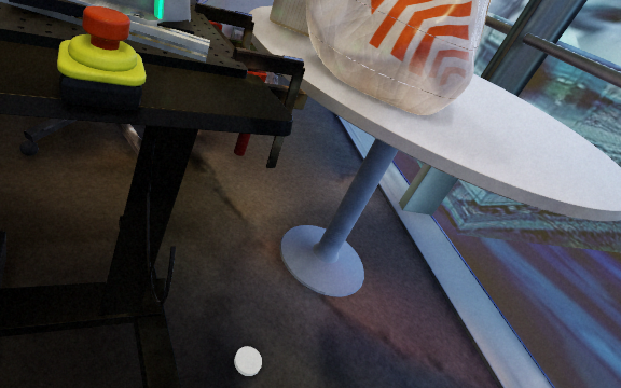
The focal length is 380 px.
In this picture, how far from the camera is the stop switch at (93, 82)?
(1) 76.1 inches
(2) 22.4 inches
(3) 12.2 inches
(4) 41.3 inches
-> 3
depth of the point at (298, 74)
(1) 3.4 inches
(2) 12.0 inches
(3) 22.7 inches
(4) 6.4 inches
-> 3
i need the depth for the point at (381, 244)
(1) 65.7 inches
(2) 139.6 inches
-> 1
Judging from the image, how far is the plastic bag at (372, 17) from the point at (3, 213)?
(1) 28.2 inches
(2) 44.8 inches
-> 2
